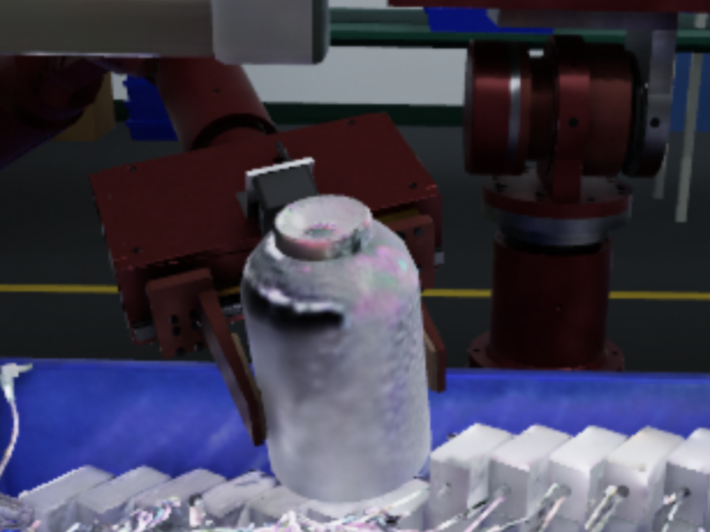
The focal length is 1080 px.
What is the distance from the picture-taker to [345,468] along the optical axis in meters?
0.396

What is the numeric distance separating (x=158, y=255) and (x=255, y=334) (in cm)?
8.0

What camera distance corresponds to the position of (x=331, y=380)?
1.234ft

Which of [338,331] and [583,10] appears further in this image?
[583,10]

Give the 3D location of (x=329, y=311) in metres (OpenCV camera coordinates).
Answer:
(-0.008, 0.015, 0.364)

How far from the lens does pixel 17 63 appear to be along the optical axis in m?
0.635

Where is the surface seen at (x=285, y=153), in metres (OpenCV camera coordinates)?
(-0.030, -0.049, 0.479)

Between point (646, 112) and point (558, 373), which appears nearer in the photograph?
point (558, 373)

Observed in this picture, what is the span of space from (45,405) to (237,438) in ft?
0.390

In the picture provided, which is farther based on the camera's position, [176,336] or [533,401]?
[533,401]

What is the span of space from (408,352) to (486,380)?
267mm

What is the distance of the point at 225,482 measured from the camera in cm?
64.2

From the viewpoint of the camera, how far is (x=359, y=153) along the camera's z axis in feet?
1.623

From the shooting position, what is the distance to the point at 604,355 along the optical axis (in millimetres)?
915

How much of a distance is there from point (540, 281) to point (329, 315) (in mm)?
525

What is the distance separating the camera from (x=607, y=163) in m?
0.840

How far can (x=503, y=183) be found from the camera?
89.4 cm
